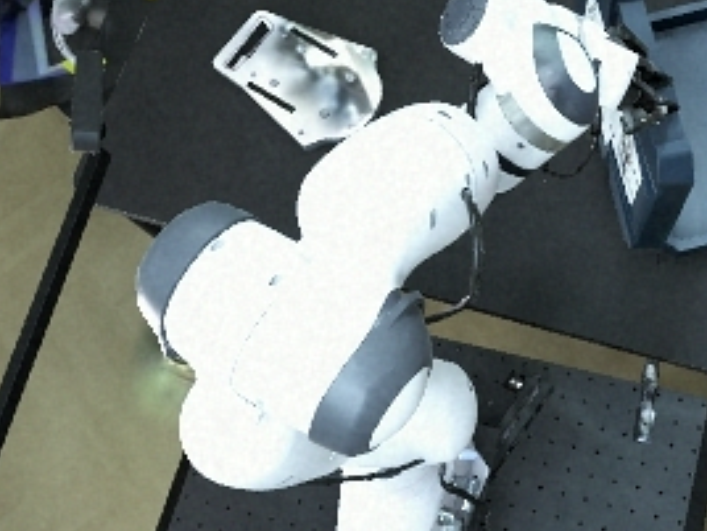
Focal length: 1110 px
**Compute the depth of the silver plate at x=336, y=91 in camera coordinates. In m, please.**
1.73 metres

**Would pixel x=17, y=38 be more than 4 metres from the camera in this shot?**
no

**I want to know how far pixel x=40, y=51 is from the camera. In m, please.**
2.17 metres

**Tell me if pixel x=478, y=62 is farther away than pixel x=96, y=33.**
no

**how far away is pixel x=383, y=165 from the camera in this shot
In m, please.**
0.77 metres

**Is pixel x=40, y=384 less than 5 metres away from where the picture was taken?**
yes

**What's the z-distance of pixel x=54, y=408 from the camera in m?**
2.54 metres

